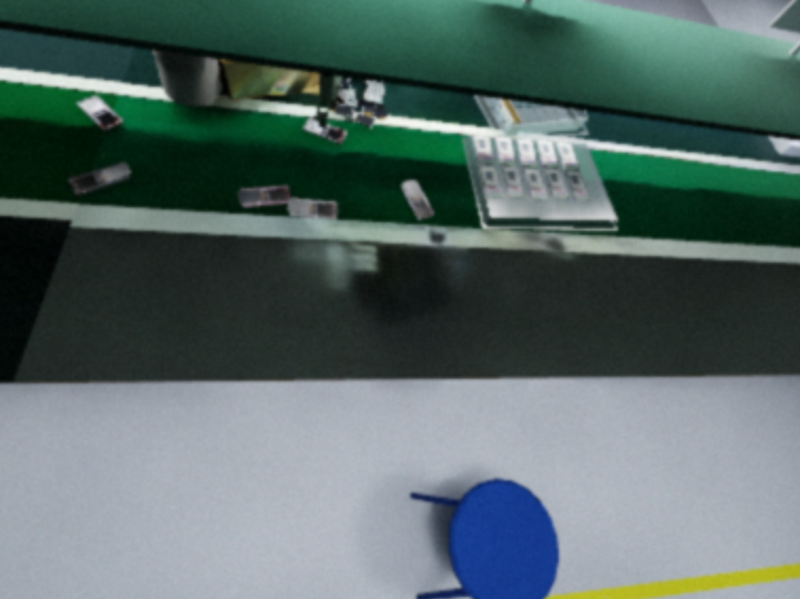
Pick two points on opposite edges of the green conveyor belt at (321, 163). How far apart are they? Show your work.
Real size: about 109.0 cm
Opposite edges: (99, 150), (469, 172)
Size in pixels = sqrt((469 - 99)^2 + (172 - 150)^2) = 371 px
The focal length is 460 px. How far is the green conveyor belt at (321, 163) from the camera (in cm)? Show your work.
Distance = focal length * real size / size in pixels = 460 * 109.0 / 371 = 135.1 cm
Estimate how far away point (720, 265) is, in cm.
160.2
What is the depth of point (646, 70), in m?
1.193
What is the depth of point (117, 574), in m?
1.398
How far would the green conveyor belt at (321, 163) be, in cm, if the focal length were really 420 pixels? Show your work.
Distance = focal length * real size / size in pixels = 420 * 109.0 / 371 = 123.4 cm
